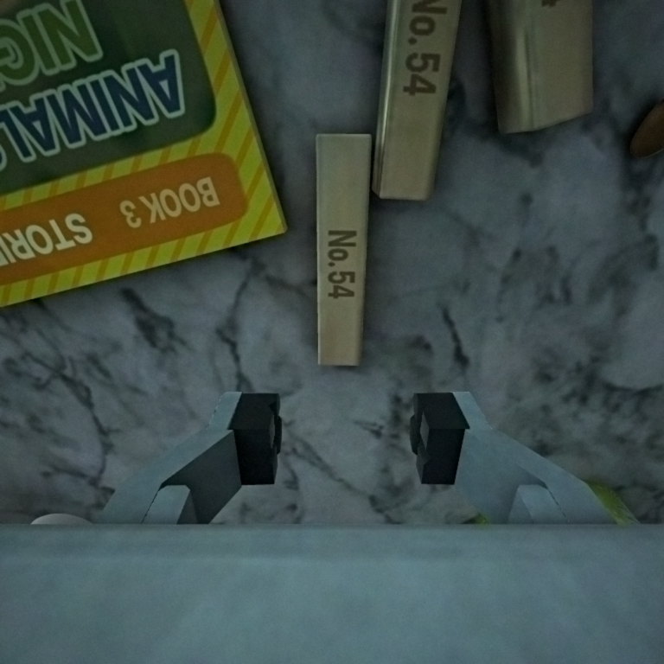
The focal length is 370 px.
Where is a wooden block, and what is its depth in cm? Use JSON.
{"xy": [334, 285], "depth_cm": 12.1}
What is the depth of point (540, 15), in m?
0.09
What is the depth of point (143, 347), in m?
0.16
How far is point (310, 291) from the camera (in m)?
0.15
